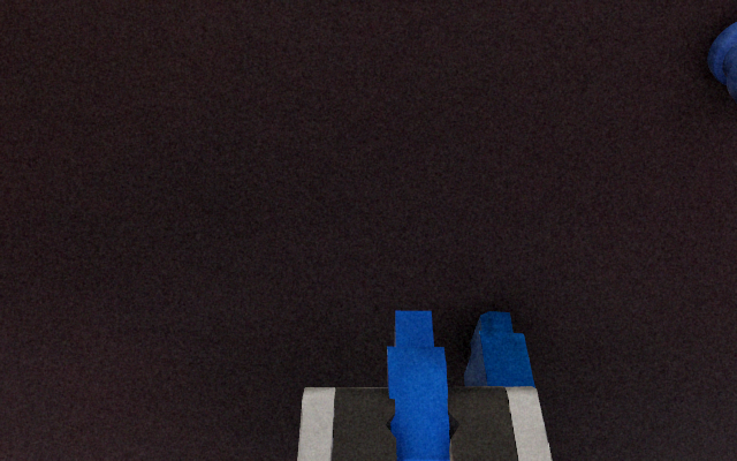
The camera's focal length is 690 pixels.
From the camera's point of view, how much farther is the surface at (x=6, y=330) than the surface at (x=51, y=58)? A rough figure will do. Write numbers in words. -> Six centimetres
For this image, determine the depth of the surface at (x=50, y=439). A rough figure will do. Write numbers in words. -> Twenty-three centimetres
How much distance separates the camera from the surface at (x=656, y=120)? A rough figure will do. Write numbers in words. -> Fifteen centimetres
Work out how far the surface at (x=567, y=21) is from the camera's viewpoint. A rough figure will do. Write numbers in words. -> Thirteen centimetres
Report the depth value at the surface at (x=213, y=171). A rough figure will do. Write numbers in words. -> Fifteen centimetres
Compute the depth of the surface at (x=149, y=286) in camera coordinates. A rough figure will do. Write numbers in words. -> Eighteen centimetres
